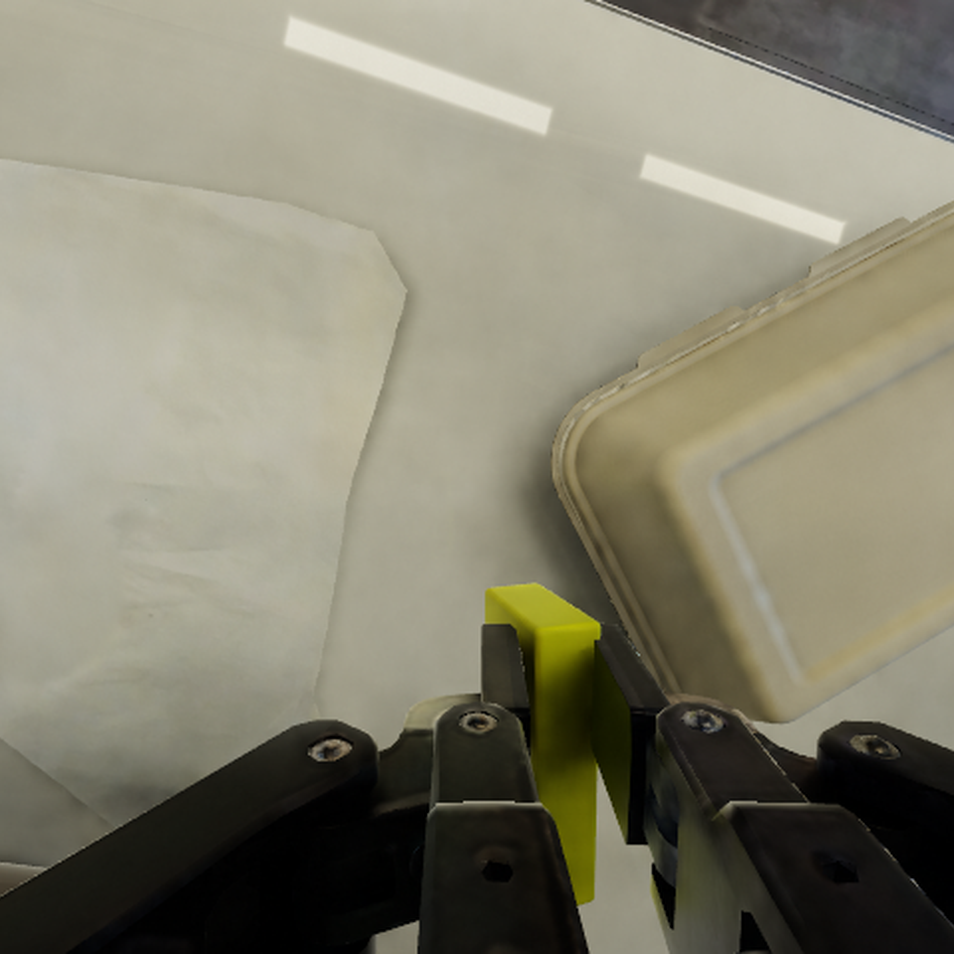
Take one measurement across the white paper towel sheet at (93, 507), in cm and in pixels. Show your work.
Actual span ≈ 24.9 cm
Edges: (41, 768), (158, 183)
Span in pixels = √((158 - 41)² + (768 - 183)²) = 597 px
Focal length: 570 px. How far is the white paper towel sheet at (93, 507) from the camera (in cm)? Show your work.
Distance from the camera = focal length · actual span / span in pixels = 570 · 24.9 / 597 = 23.8 cm
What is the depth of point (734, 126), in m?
0.259
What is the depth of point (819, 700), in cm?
20.4
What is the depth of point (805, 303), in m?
0.234
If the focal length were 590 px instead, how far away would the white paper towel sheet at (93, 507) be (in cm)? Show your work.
Distance from the camera = focal length · actual span / span in pixels = 590 · 24.9 / 597 = 24.6 cm
